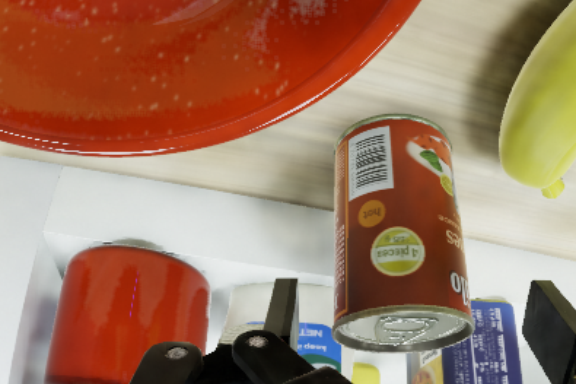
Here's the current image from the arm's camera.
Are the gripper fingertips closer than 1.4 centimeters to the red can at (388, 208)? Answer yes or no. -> No.
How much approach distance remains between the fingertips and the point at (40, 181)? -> 5.9 centimeters.
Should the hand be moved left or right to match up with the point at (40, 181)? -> Left.
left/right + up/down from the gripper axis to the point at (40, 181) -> 17.2 centimeters left and 3.0 centimeters up.
